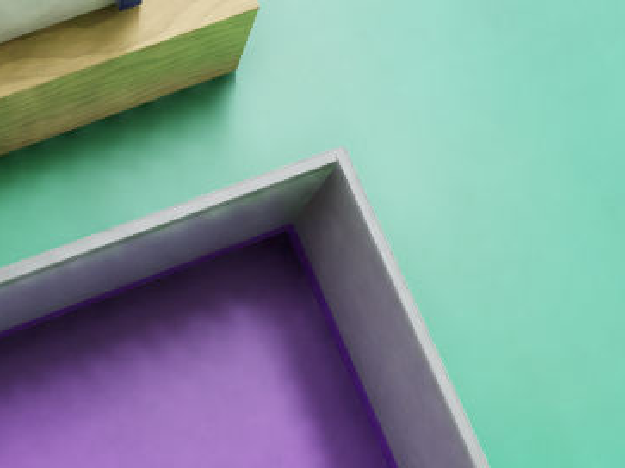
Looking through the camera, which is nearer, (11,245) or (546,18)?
(11,245)

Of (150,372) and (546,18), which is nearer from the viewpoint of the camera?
(150,372)

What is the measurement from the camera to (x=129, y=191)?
0.926 feet

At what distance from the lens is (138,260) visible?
0.240 metres

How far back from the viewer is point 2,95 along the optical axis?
0.240 meters

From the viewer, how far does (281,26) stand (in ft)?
0.996

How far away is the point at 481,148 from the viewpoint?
0.307 metres

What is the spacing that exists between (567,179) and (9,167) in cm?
15.9

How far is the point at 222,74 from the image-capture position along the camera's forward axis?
296 mm

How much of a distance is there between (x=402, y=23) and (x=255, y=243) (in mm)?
83

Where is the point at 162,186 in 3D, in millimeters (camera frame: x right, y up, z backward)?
(-41, 13, -284)

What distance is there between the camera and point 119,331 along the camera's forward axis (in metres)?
0.268

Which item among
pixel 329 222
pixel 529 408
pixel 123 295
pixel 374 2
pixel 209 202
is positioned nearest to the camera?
pixel 209 202

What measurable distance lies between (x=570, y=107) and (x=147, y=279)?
0.138 metres

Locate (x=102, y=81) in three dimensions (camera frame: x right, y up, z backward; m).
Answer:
(-0.053, 0.038, -0.259)

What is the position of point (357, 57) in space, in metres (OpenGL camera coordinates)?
(0.013, 0.052, -0.306)

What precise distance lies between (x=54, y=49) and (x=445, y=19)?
0.410 feet

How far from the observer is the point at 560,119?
0.315 meters

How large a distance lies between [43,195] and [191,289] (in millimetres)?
47

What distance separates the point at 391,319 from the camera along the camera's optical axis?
0.232 metres

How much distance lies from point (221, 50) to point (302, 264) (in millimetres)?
61

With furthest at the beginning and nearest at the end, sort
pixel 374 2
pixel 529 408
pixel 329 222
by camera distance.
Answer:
1. pixel 374 2
2. pixel 529 408
3. pixel 329 222
